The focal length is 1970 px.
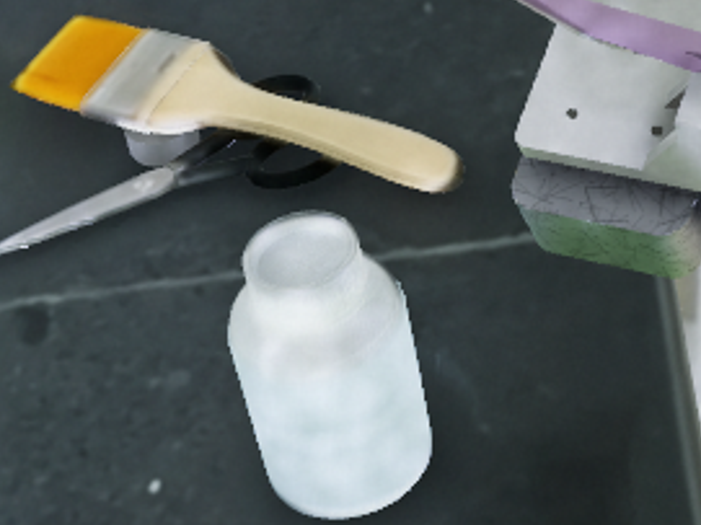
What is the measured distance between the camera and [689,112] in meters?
0.400

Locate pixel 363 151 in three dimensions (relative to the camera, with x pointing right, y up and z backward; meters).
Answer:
(0.004, 0.037, -0.660)

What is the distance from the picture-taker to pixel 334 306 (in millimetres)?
534

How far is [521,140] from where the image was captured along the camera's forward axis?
1.431 feet

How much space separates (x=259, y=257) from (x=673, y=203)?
0.495 ft

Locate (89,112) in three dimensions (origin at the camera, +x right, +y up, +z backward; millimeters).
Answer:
(-90, 51, -689)

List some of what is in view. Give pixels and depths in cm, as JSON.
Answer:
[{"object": "white bottle", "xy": [319, 355], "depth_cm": 53.6}, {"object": "scissors", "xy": [84, 215], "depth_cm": 67.4}, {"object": "wooden paint brush", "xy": [184, 99], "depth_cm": 68.5}]

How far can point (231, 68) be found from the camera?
0.696 m

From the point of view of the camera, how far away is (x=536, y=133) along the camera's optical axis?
0.436 meters

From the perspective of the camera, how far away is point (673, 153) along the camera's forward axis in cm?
41.2

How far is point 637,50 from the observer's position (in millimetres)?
383

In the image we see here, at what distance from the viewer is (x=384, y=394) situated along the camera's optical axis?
1.809 ft
